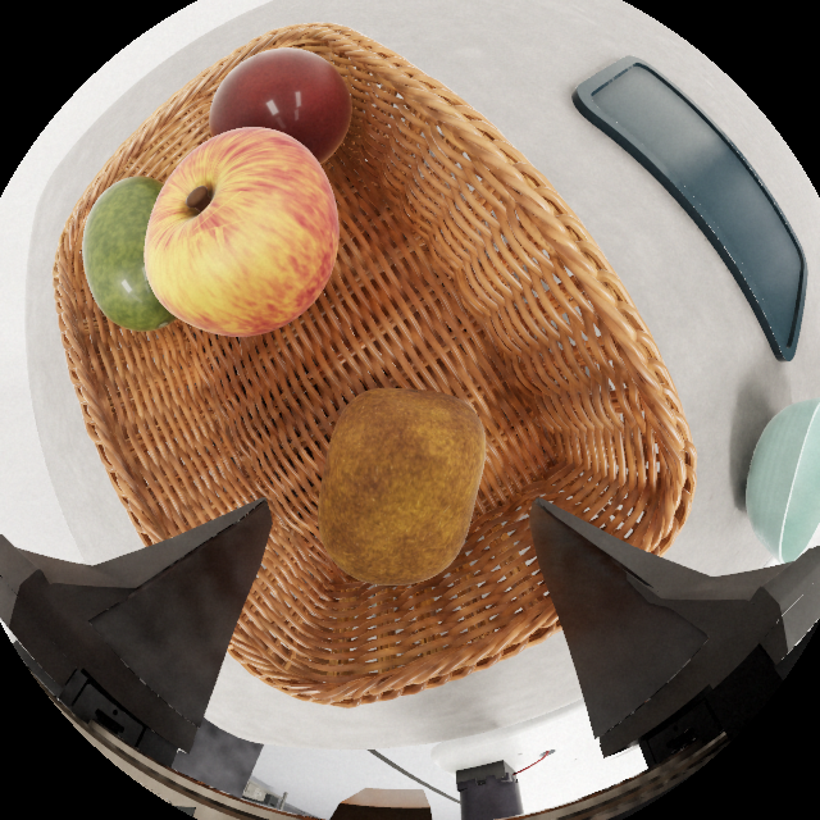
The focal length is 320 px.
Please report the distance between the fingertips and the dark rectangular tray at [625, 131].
257 millimetres
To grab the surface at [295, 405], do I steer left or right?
left
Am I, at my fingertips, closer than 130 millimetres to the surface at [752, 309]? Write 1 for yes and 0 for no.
0
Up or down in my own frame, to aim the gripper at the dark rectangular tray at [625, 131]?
up
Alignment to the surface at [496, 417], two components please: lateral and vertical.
39 millimetres to the right, 20 millimetres up
